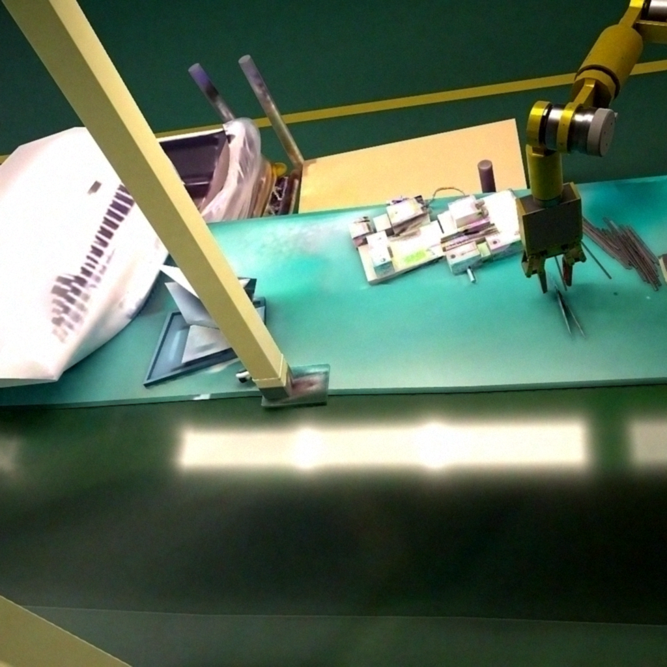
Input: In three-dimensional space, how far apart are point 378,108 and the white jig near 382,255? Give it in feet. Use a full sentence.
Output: The white jig near 382,255 lies at a distance from point 378,108 of about 5.7 ft.
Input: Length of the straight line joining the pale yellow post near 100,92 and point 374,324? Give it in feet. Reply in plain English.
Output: Straight-line distance, the pale yellow post near 100,92 to point 374,324: 2.4 ft.
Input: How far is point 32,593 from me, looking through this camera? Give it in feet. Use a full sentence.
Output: The depth of point 32,593 is 4.4 ft.
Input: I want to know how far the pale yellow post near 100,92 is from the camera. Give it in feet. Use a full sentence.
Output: The camera is separated from the pale yellow post near 100,92 by 2.9 ft.
